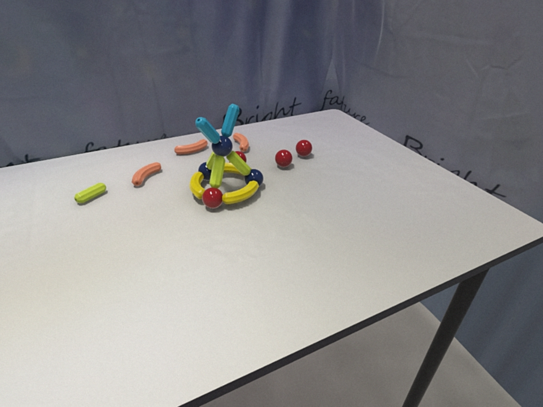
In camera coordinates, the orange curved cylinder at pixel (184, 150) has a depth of 29 inches.
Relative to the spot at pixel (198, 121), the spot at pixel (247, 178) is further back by 4 inches.
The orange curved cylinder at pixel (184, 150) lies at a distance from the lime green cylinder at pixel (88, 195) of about 8 inches.
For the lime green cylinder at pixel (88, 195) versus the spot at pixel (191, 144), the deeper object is the spot at pixel (191, 144).
